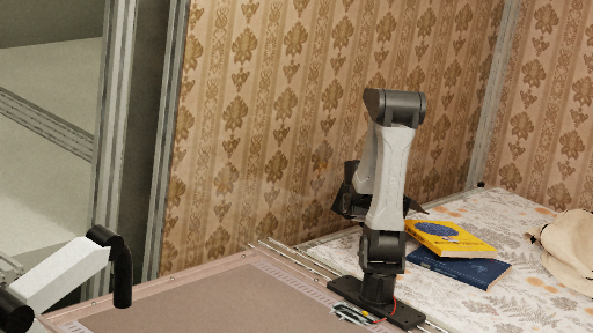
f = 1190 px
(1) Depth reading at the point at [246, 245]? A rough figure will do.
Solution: roughly 8 feet
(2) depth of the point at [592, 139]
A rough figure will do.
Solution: roughly 9 feet
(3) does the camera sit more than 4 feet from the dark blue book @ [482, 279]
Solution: yes
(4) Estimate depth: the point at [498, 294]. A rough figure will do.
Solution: roughly 8 feet
